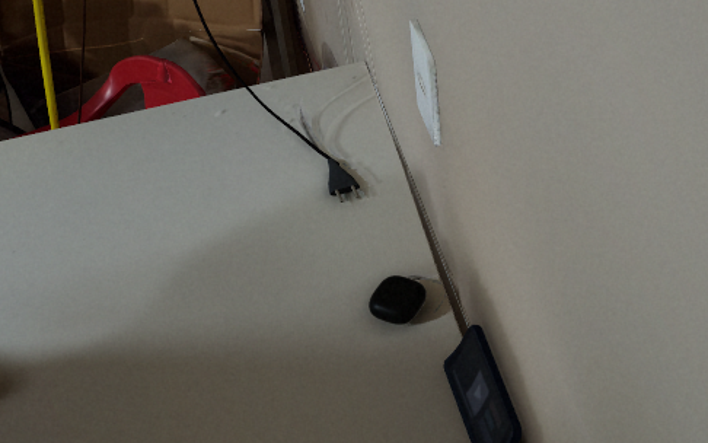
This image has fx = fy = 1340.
Comparing how far the spot at pixel (x=5, y=131) and the yellow pole at (x=50, y=91) are from the camera, the nearer is the yellow pole at (x=50, y=91).
Weighing the dark blue phone at (x=493, y=429) against the black power cord at (x=338, y=181) for camera distance, the nearer is the dark blue phone.
The depth of the spot at pixel (x=504, y=395) is 1.2m.
